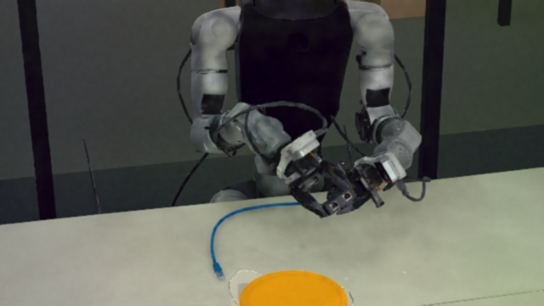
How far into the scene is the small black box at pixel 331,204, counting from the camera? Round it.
~2.1 m
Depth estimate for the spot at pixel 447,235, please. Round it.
~2.2 m
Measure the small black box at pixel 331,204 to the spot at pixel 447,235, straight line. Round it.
~0.2 m
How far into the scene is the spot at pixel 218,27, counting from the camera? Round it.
~2.3 m
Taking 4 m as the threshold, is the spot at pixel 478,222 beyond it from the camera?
no
